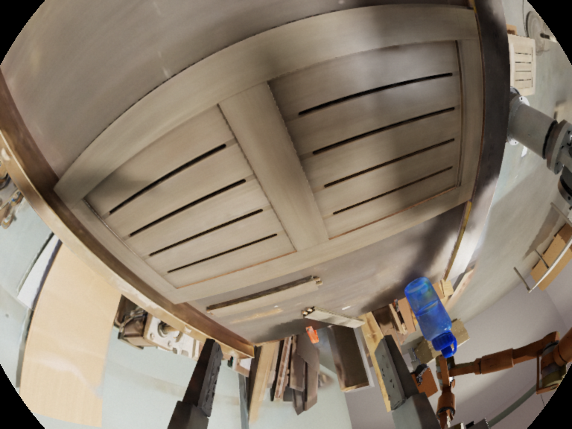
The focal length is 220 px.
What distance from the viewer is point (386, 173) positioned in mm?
325

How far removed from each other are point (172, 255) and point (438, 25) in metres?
0.579

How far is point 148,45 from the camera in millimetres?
176

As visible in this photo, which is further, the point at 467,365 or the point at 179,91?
the point at 467,365

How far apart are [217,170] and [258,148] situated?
0.065 m

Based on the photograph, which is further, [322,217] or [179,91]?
[322,217]

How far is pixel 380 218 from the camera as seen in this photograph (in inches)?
15.19

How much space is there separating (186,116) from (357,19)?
23.5cm

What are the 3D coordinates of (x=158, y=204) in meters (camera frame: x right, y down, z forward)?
(-0.200, -0.016, 0.309)

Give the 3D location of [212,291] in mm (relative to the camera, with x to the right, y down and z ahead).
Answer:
(-165, 173, 460)

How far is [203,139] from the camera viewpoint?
0.851ft

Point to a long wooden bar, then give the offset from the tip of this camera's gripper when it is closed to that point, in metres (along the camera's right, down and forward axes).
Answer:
[261, 298], offset (-0.065, 0.125, 0.396)

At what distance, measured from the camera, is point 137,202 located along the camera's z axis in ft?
0.984

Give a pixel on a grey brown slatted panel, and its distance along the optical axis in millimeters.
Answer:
(239, 96), 228 millimeters

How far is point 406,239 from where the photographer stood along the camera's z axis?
456 mm

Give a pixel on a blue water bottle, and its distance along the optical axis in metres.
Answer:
(425, 292), 0.540 metres

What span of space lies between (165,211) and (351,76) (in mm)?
330

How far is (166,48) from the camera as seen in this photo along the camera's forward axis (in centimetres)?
18.5

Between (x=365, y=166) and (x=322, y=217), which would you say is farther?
(x=322, y=217)

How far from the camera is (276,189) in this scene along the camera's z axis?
316mm
